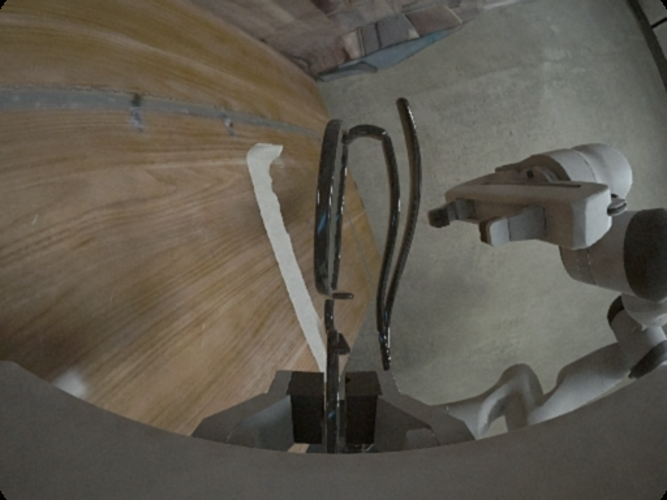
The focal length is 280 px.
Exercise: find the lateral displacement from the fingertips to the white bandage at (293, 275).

Left 0.067m

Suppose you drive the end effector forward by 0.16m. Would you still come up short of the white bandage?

Yes

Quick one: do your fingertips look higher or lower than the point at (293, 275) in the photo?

Lower

